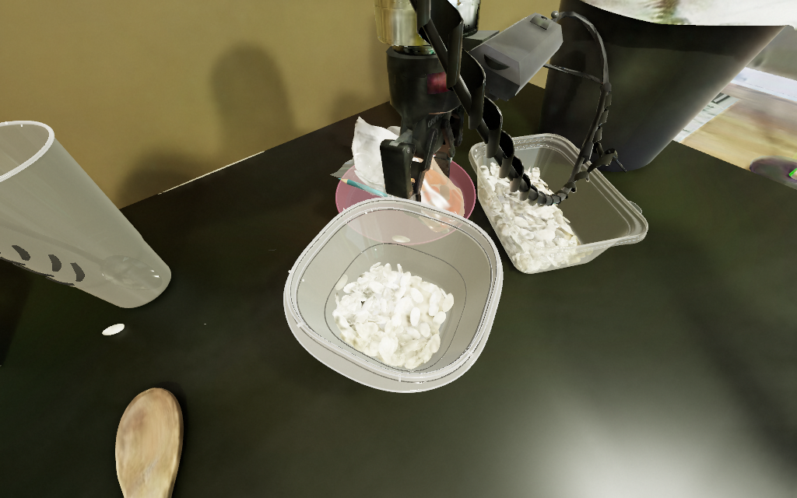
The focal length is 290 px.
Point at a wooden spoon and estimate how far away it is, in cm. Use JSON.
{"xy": [149, 429], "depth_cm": 24.3}
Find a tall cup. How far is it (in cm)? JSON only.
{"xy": [45, 205], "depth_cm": 21.0}
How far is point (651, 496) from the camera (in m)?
0.214
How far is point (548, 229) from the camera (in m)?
0.349
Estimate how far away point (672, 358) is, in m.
0.272
